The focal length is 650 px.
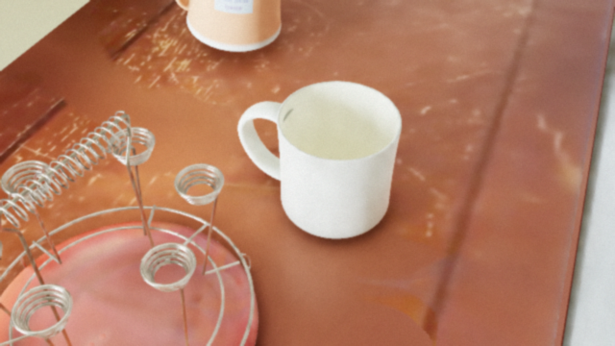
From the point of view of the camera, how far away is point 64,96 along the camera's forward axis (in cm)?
63.2

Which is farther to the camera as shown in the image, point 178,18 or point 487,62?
point 178,18

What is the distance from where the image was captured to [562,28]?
0.725 metres

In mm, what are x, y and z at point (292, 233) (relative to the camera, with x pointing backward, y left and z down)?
(-512, 12, 48)

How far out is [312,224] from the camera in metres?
0.492

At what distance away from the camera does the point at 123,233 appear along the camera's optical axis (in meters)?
0.500

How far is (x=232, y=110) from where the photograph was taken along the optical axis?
2.033 feet

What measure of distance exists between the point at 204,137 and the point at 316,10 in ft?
0.808

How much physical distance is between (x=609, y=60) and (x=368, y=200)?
43.8cm

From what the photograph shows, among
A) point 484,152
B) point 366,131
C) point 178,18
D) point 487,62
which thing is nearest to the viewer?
point 366,131

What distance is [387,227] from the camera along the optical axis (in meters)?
0.517

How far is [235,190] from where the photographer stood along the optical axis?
54.4 centimetres

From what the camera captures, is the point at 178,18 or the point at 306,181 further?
the point at 178,18

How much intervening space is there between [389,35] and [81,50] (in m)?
0.333

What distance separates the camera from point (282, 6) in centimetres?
75.5

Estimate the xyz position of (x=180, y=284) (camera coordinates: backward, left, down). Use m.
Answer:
(-0.334, 0.066, 0.057)

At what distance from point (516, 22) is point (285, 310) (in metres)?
0.459
